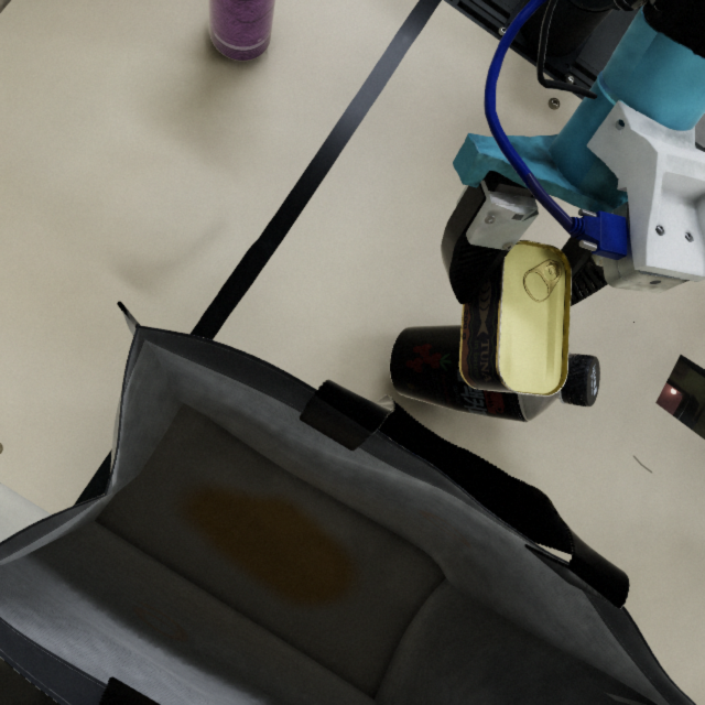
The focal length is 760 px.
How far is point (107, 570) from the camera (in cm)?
48.4
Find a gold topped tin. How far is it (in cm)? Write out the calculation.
Position in the image: (535, 323)
Endpoints: (461, 315), (570, 320)
Apparent span = sqrt((570 - 461)**2 + (320 - 315)**2) = 109 px
Actual span ~ 7.2 cm
Depth = focal length * actual span / apparent span = 760 * 7.2 / 109 = 50.2 cm
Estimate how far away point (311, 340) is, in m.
0.685
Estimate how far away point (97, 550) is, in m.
0.519
